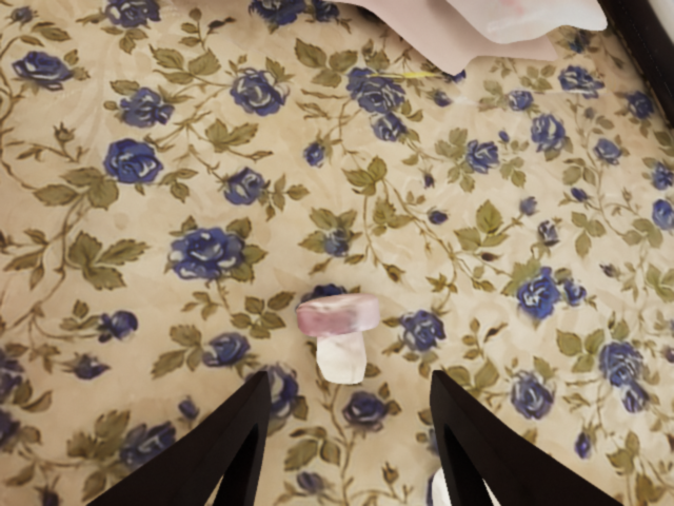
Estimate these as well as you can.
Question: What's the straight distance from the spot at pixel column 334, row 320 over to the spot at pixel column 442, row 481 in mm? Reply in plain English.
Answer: Straight-line distance, the spot at pixel column 334, row 320 to the spot at pixel column 442, row 481: 93 millimetres.

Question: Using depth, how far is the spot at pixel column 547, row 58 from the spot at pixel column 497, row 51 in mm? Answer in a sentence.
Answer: distance from the spot at pixel column 547, row 58 to the spot at pixel column 497, row 51 is roughly 36 millimetres

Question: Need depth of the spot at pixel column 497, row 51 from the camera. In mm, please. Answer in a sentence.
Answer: The camera is separated from the spot at pixel column 497, row 51 by 184 millimetres.

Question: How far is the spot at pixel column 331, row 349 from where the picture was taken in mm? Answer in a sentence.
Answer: The camera depth at the spot at pixel column 331, row 349 is 122 millimetres.

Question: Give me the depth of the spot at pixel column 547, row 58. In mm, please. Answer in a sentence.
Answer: Looking through the camera, the spot at pixel column 547, row 58 is about 193 millimetres away.

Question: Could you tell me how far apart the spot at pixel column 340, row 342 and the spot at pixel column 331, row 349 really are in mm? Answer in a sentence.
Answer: The Euclidean distance from the spot at pixel column 340, row 342 to the spot at pixel column 331, row 349 measures 5 millimetres.

